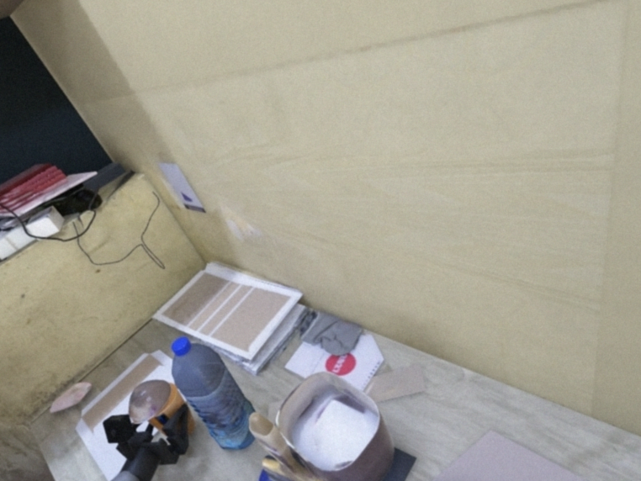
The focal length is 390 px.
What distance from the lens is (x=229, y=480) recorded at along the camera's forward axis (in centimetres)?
73.7

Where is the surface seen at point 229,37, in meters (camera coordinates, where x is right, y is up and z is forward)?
(-0.135, 0.300, 0.582)

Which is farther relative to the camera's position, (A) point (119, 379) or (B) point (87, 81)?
(A) point (119, 379)

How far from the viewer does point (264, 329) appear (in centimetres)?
95.1

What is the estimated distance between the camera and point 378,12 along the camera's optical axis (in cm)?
41.8

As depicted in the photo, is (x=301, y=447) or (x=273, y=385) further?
(x=273, y=385)

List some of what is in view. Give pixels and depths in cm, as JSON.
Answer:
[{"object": "blue water bottle", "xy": [216, 408], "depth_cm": 70.2}, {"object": "beige rectangular card", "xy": [406, 380], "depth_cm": 77.3}]

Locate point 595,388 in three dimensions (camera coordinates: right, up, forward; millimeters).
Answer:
(403, -218, 576)

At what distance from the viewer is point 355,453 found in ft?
2.045

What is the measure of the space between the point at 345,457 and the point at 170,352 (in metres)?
0.646

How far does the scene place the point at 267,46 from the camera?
0.548 metres

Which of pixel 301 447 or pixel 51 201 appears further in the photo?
pixel 51 201

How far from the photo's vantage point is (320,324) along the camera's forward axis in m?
0.959

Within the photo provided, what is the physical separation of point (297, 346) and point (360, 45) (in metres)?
0.692

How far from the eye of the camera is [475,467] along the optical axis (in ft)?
2.019

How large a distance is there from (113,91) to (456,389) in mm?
1000

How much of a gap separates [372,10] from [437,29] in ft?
0.250

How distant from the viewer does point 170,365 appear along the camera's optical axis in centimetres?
103.4
